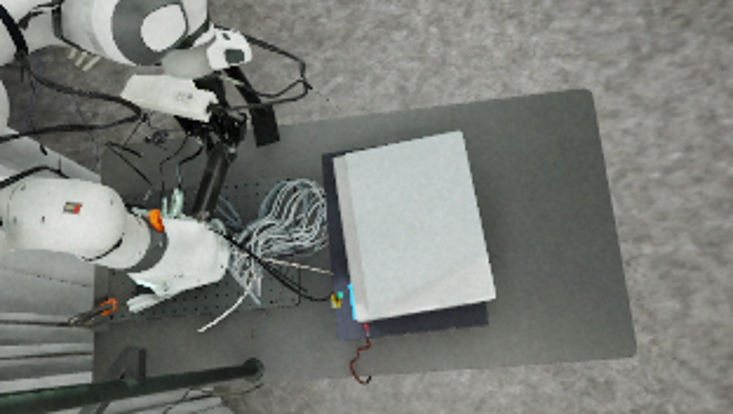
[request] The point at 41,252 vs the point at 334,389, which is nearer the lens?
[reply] The point at 41,252
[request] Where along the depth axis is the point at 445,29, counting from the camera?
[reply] 2.32 meters
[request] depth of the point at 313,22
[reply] 2.42 meters
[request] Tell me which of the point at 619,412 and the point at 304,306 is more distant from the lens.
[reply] The point at 619,412
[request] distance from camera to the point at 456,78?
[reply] 2.23 meters
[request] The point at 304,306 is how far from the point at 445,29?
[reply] 1.77 meters
